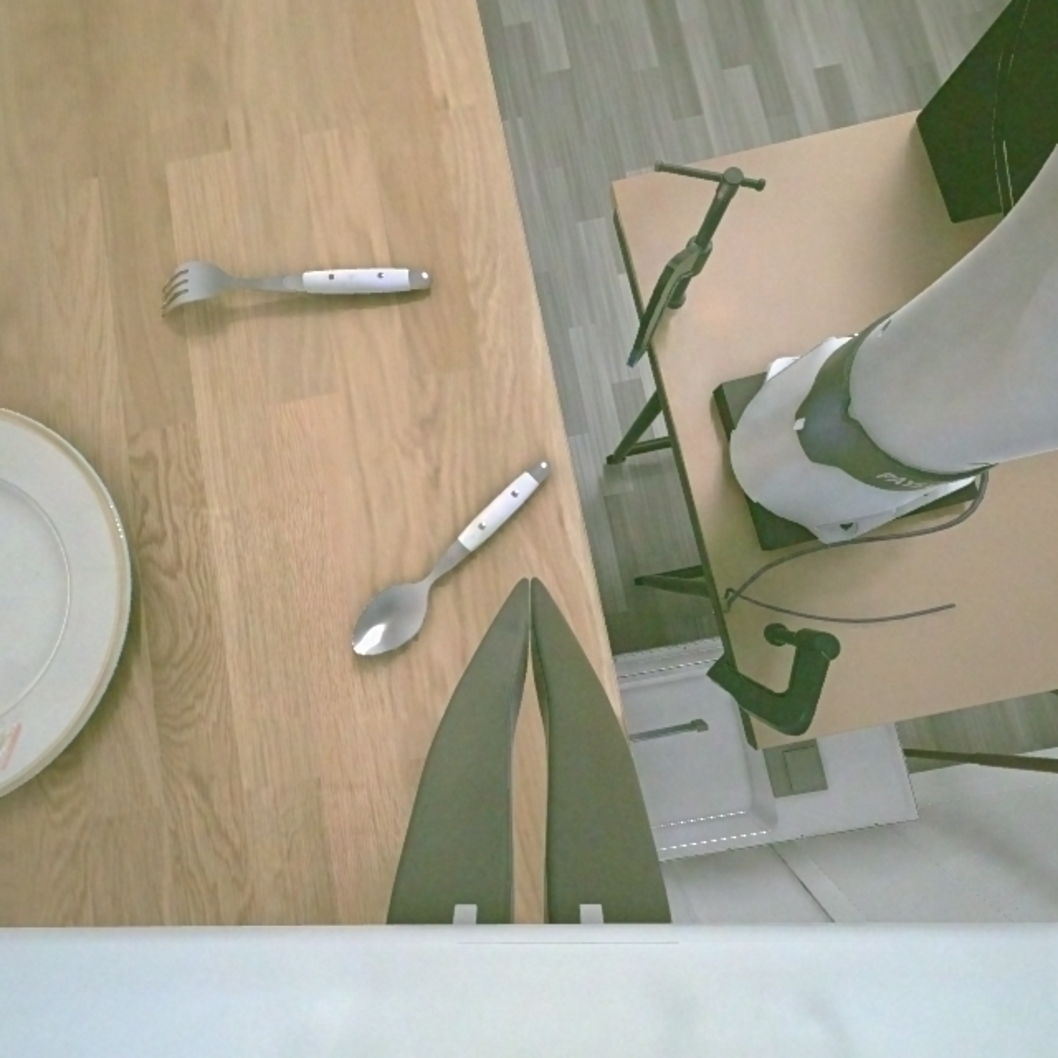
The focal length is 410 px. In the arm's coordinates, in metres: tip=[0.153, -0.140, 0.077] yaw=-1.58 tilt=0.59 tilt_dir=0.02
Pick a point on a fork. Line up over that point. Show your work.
Fork: at (209, 275)
Spot straight below the gripper: (533, 581)
Gap right in the image ≈ -0.214 m
Gap up in the image ≈ 0.202 m
Image right, in the arm's axes = (cos(yaw), sin(yaw)) = (cos(-1.58), sin(-1.58)) = (-0.009, -1.000)
Image up, in the arm's axes = (-sin(yaw), cos(yaw)) = (1.000, -0.009)
Move = gap right * image right + gap up * image up = -0.214 * (-0.009, -1.000) + 0.202 * (1.000, -0.009) = (0.204, 0.212) m
Target = tip + move = (0.153, -0.140) + (0.204, 0.212) = (0.357, 0.072) m
Distance to move = sqrt(0.204^2 + 0.212^2) = 0.294 m
Lined up before moving (within 0.02 m)? 0.294 >= 0.02, so no
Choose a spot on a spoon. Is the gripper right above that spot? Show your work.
Spoon: at (400, 615)
Spot straight below the gripper: (533, 581)
Gap right in the image ≈ -0.087 m
Gap up in the image ≈ -0.022 m
Image right, in the arm's axes = (cos(yaw), sin(yaw)) = (cos(-1.58), sin(-1.58)) = (-0.009, -1.000)
Image up, in the arm's axes = (-sin(yaw), cos(yaw)) = (1.000, -0.009)
Move = gap right * image right + gap up * image up = -0.087 * (-0.009, -1.000) + (-0.022) * (1.000, -0.009) = (-0.021, 0.087) m
Target = tip + move = (0.153, -0.140) + (-0.021, 0.087) = (0.132, -0.053) m
Distance to move = sqrt((-0.021)^2 + 0.087^2) = 0.089 m
Lined up (within 0.02 m)? 0.089 >= 0.02, so no
